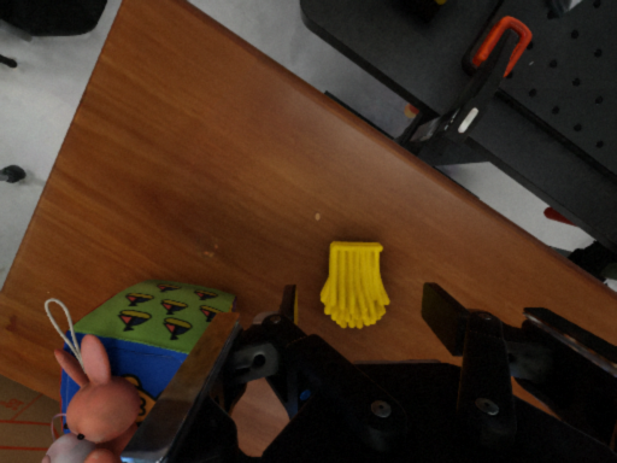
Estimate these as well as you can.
Query: Ignoring left-right and up-down, how far ahead of the fingers along the approach axis is the yellow toy located at (358, 302)? (Unit: millimetres) Digits only.
Result: 32
Query: Distance from the jaw tips to point (134, 281) along the approach axis? (Unit: millimetres) Digits only.
Result: 55
Query: How far forward is point (144, 87), measured from the fingertips along where the gripper points? (Unit: millimetres) Digits only.
Result: 56
Query: How far is the yellow toy located at (358, 302) displaced sideways from the gripper fingers? (Unit: millimetres)
Result: 7 right
Query: Which way is point (316, 289) from the fingertips, left or right, and how far? (Unit: millimetres)
Result: 23 left
Query: What's the depth of point (316, 289) in this frame? (Unit: millimetres) Digits only.
Result: 227
